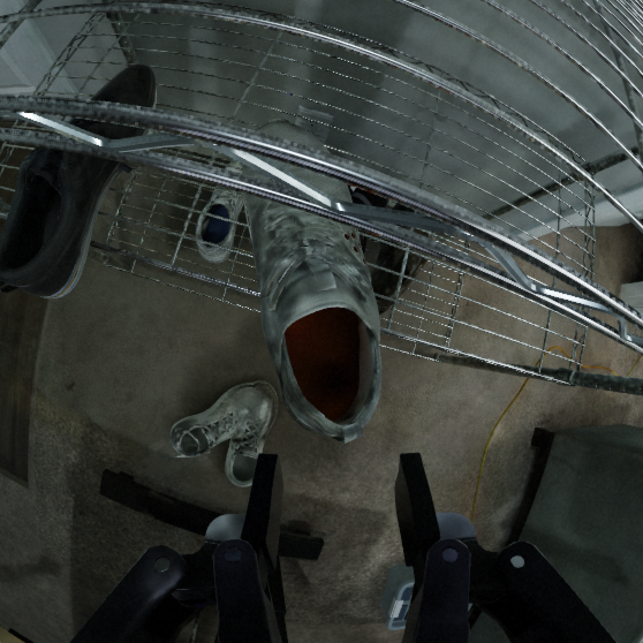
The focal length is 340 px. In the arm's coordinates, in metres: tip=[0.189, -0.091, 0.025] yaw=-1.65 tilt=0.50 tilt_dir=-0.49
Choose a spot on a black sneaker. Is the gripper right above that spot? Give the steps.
Black sneaker: at (74, 188)
Going straight down, the gripper lands at: (303, 404)
Gap right in the picture ≈ -0.207 m
Gap up in the picture ≈ 0.172 m
Picture right, in the arm's axes = (cos(yaw), sin(yaw)) = (cos(-1.65), sin(-1.65)) = (-0.079, -0.997)
Picture up, in the arm's axes = (-sin(yaw), cos(yaw)) = (0.997, -0.079)
Move = gap right × picture right + gap up × picture up = -0.207 × (-0.079, -0.997) + 0.172 × (0.997, -0.079) = (0.188, 0.193) m
Target = tip + move = (0.189, -0.091) + (0.188, 0.193) = (0.377, 0.102) m
Length of the move = √(0.188² + 0.193²) = 0.269 m
Lined up (within 0.02 m)? 0.269 ≥ 0.02, so no
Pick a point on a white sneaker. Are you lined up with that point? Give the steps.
White sneaker: at (320, 271)
Going straight down, the gripper lands at: (303, 404)
Gap right in the picture ≈ 0.009 m
Gap up in the picture ≈ 0.091 m
Picture right, in the arm's axes = (cos(yaw), sin(yaw)) = (cos(-1.65), sin(-1.65)) = (-0.079, -0.997)
Picture up, in the arm's axes = (-sin(yaw), cos(yaw)) = (0.997, -0.079)
Move = gap right × picture right + gap up × picture up = 0.009 × (-0.079, -0.997) + 0.091 × (0.997, -0.079) = (0.090, -0.016) m
Target = tip + move = (0.189, -0.091) + (0.090, -0.016) = (0.279, -0.107) m
Length of the move = √(0.090² + (-0.016)²) = 0.091 m
Lined up (within 0.02 m)? 0.091 ≥ 0.02, so no
